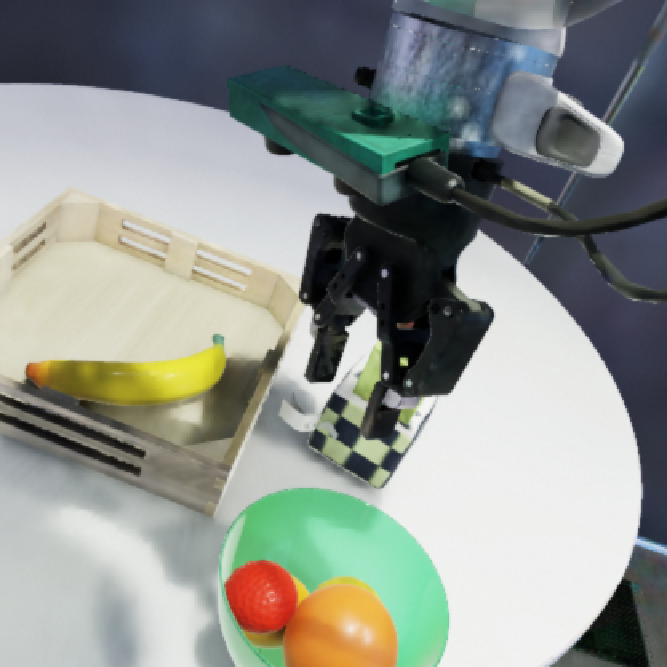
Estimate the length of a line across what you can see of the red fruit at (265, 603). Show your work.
True size ≈ 4.4 cm
Endpoints: (245, 563), (279, 630)
Apparent size = √((279 - 245)² + (630 - 563)²) = 75 px
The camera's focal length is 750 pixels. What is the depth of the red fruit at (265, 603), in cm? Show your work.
Depth = focal length × true size / apparent size = 750 × 4.4 / 75 = 44.0 cm
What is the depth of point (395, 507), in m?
0.652
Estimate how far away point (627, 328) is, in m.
1.519
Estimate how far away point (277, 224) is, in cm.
98.1
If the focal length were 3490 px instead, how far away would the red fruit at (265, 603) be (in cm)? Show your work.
Depth = focal length × true size / apparent size = 3490 × 4.4 / 75 = 204.7 cm
